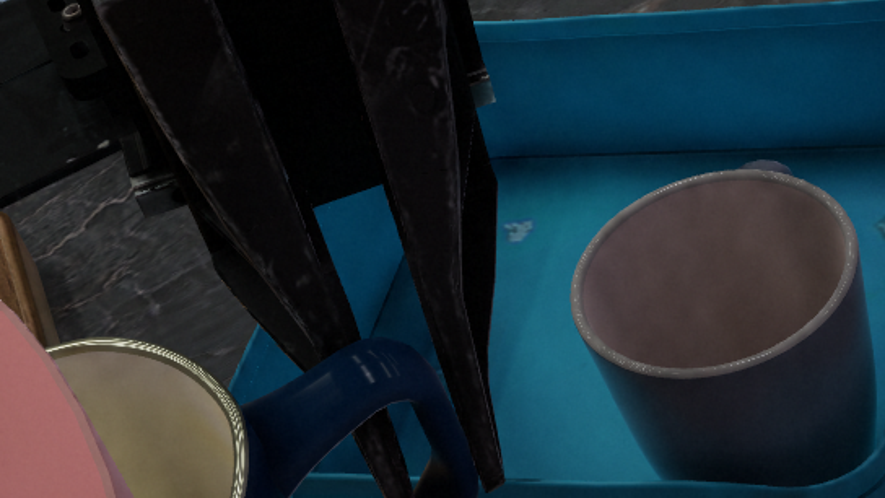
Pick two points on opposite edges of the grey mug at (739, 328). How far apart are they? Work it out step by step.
Actual size ≈ 6.6 cm
Endpoints: (588, 350), (866, 311)
Size in the image = √((866 − 588)² + (350 − 311)²) = 281 px
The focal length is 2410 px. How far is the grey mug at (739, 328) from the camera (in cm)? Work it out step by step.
Distance = focal length × actual size / size in the image = 2410 × 6.6 / 281 = 56.6 cm
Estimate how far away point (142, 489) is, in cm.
49.3
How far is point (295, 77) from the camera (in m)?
0.488
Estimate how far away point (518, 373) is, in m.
0.695
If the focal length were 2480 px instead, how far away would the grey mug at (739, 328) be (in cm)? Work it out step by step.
Distance = focal length × actual size / size in the image = 2480 × 6.6 / 281 = 58.2 cm
